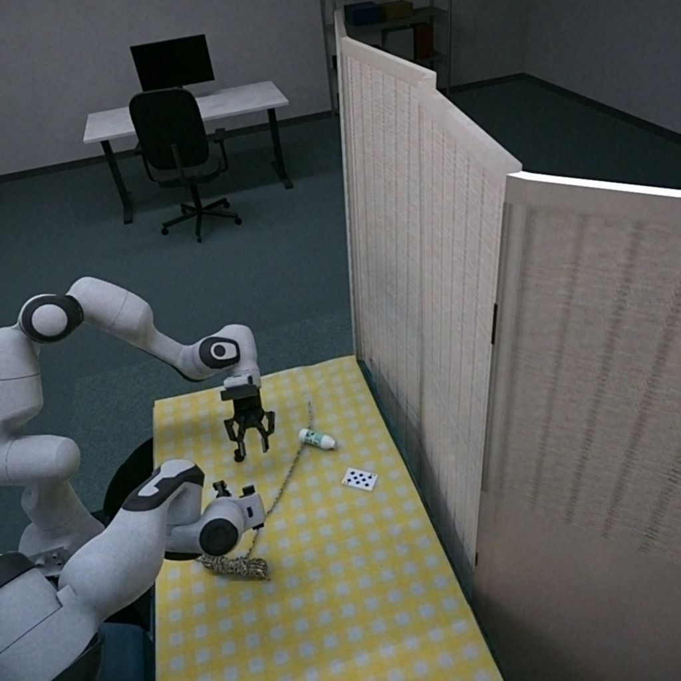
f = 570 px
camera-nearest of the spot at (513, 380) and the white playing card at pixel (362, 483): the spot at (513, 380)
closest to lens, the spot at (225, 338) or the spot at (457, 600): the spot at (457, 600)
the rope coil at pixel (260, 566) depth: 1.37 m
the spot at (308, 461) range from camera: 1.66 m
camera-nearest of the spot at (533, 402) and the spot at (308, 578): the spot at (533, 402)
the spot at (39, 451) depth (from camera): 1.25 m
